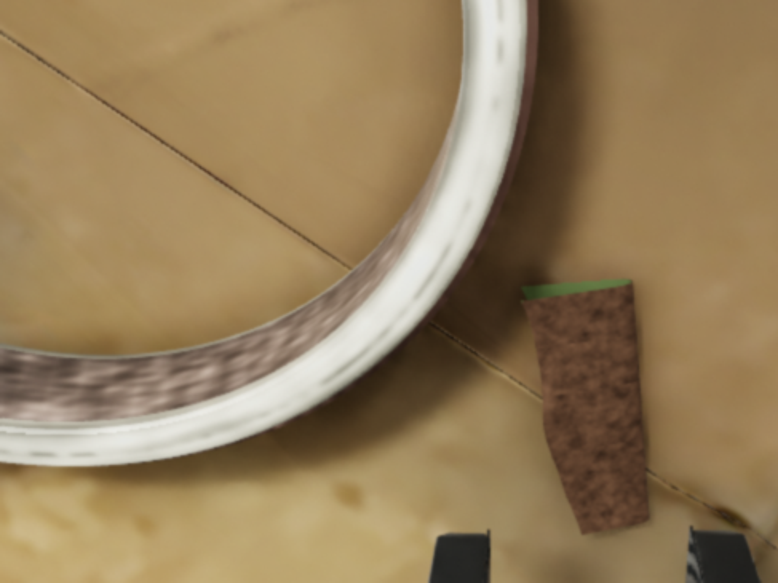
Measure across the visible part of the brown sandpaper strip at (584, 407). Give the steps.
Physical size ≈ 1.9 cm
Opposite edges: (543, 411), (641, 403)
Size in pixels = sqrt((641 - 543)^2 + (411 - 403)^2) = 98 px
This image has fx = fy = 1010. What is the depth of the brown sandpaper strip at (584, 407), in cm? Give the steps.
Distance from the camera = focal length * physical size / size in pixels = 1010 * 1.9 / 98 = 19.6 cm
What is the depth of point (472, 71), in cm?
14.0
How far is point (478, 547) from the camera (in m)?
0.159
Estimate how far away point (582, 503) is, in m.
0.202
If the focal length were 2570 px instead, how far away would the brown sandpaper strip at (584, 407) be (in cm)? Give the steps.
Distance from the camera = focal length * physical size / size in pixels = 2570 * 1.9 / 98 = 49.8 cm
